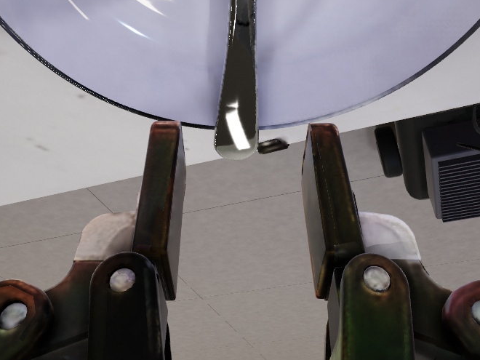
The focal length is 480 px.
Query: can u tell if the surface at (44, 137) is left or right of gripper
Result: left
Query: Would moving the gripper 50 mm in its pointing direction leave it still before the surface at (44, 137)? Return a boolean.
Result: True
